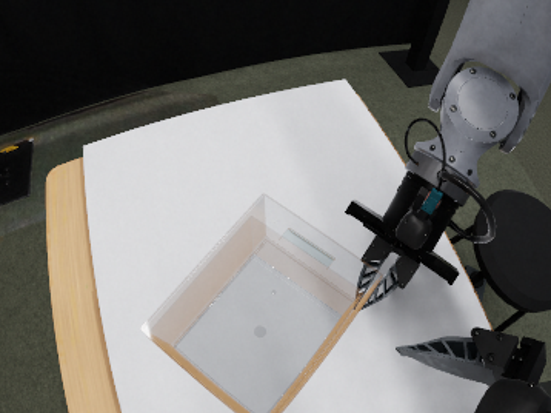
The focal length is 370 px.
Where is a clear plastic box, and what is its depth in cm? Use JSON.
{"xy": [288, 322], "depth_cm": 33.2}
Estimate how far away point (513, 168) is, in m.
1.40
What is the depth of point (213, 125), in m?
0.60
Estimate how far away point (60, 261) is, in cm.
51.3
